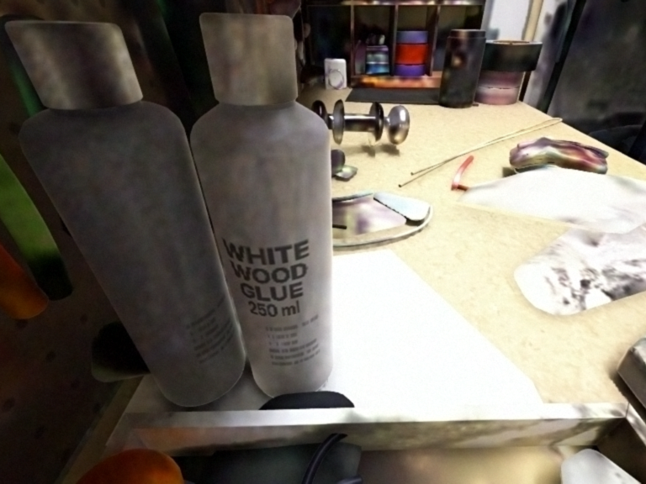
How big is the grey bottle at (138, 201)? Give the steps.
Real size ≈ 17.0 cm
Edge pixels: (34, 20), (240, 376)
Apparent size = √((240 − 34)² + (376 − 20)²) = 411 px
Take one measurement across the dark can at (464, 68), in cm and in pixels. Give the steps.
Real size ≈ 8.4 cm
Edge pixels: (443, 65), (480, 71)
Apparent size = √((480 − 443)² + (71 − 65)²) = 37 px
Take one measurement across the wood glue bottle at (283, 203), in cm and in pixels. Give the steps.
Real size ≈ 4.6 cm
Edge pixels: (207, 205), (331, 202)
Apparent size = √((331 − 207)² + (205 − 202)²) = 124 px
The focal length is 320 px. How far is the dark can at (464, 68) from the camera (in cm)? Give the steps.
Depth = focal length × real size / apparent size = 320 × 8.4 / 37 = 72.6 cm
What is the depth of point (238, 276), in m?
0.13
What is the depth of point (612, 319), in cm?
24.2
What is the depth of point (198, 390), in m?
0.17
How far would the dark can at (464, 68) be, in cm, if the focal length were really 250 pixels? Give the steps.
Depth = focal length × real size / apparent size = 250 × 8.4 / 37 = 56.8 cm
